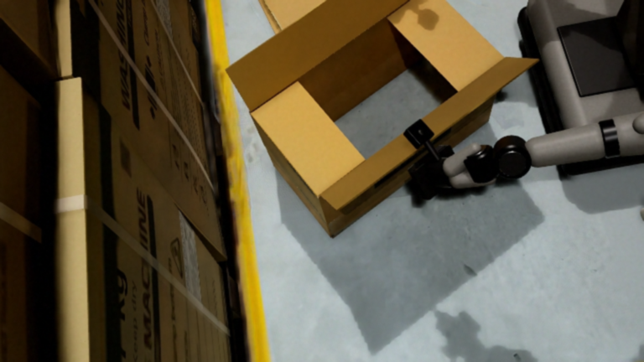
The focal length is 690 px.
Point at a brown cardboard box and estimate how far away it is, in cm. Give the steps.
Position in the image: (340, 71)
Opposite edges: (270, 160), (462, 16)
Size in pixels = √((462 − 270)² + (160 − 16)²) = 240 px
Physical size ≈ 56.4 cm
Depth = focal length × physical size / size in pixels = 690 × 56.4 / 240 = 162.2 cm
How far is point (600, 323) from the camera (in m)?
1.64
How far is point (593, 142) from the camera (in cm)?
113.4
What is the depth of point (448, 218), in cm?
177.4
